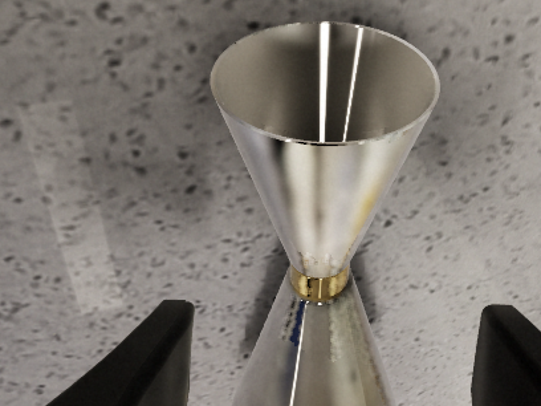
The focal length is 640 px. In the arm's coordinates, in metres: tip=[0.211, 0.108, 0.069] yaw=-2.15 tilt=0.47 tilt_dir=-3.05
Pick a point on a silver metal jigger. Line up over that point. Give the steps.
Silver metal jigger: at (309, 130)
Spot straight below the gripper: (311, 268)
Offset right in the picture ≈ 0.005 m
Offset up in the picture ≈ 0.020 m
Picture right, in the arm's axes = (cos(yaw), sin(yaw)) = (cos(-2.15), sin(-2.15)) = (-0.547, -0.837)
Picture up, in the arm's axes = (-sin(yaw), cos(yaw)) = (0.837, -0.547)
Move = offset right * picture right + offset up * picture up = 0.005 * (-0.547, -0.837) + 0.020 * (0.837, -0.547) = (0.014, -0.015) m
Goal = tip + move = (0.211, 0.108) + (0.014, -0.015) = (0.225, 0.093) m
Distance to move = sqrt(0.014^2 + (-0.015)^2) = 0.021 m
Lined up already (within 0.02 m)? 0.021 >= 0.02, so no
